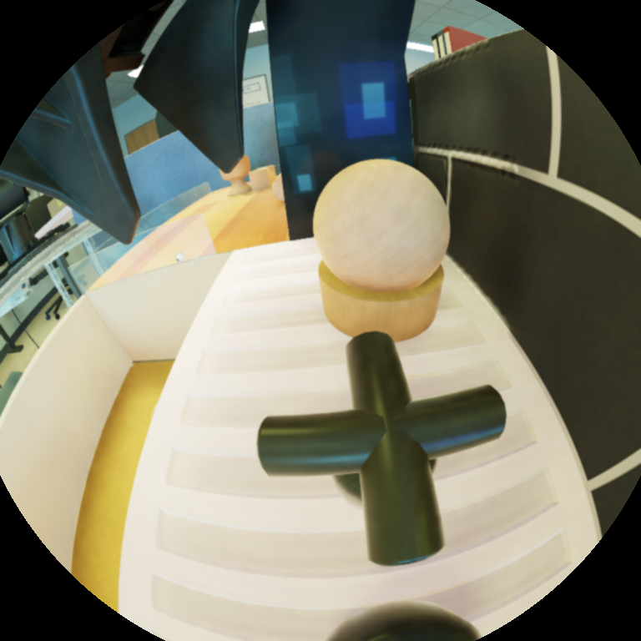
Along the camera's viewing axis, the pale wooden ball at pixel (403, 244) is 2.0 inches out.
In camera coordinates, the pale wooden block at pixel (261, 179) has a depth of 12.1 inches.
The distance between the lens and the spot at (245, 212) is 8.6 inches.
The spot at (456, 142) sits 2.8 inches from the camera.
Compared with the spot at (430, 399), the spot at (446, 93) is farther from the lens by 1.2 inches.
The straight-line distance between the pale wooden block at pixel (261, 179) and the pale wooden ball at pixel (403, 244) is 13.2 inches.
